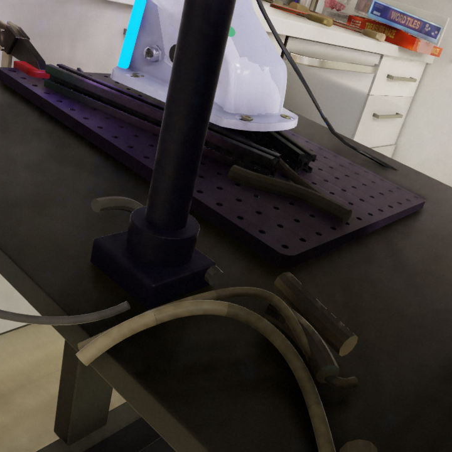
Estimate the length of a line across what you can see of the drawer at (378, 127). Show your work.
Actual size ≈ 22.6 cm
Edges: (371, 146), (390, 96)
Apparent size = sqrt((390 - 371)^2 + (146 - 96)^2) = 53 px
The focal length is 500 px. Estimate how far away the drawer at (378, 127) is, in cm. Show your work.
Distance = focal length * actual size / apparent size = 500 * 22.6 / 53 = 213.2 cm
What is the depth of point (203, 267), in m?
0.329
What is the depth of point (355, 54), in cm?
172.7
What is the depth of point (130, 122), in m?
0.541
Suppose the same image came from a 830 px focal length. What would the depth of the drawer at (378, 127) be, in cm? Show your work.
Distance = focal length * actual size / apparent size = 830 * 22.6 / 53 = 353.9 cm
